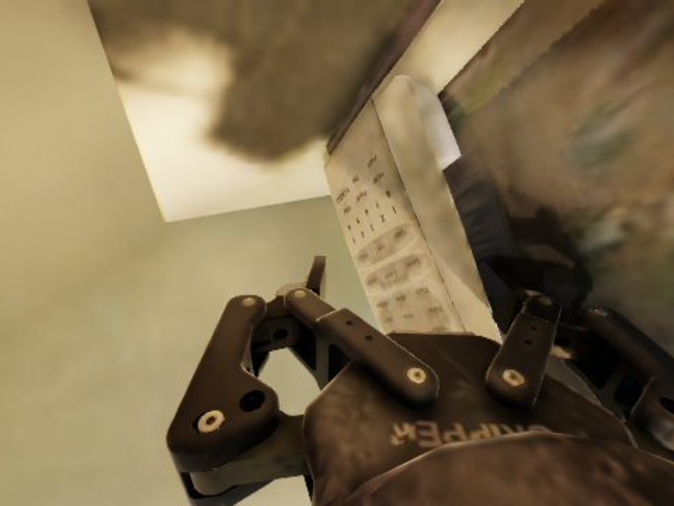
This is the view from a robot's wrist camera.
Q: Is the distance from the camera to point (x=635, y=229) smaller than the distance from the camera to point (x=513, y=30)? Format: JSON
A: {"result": true}
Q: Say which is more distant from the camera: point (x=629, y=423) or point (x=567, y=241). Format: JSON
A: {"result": "point (x=567, y=241)"}
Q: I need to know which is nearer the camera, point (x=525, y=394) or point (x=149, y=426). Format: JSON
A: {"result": "point (x=525, y=394)"}
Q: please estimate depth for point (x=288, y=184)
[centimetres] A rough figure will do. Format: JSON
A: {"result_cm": 35}
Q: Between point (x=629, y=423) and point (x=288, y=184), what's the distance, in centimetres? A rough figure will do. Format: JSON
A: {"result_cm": 34}
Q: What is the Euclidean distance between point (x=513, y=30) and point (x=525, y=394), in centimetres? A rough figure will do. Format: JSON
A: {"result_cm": 15}
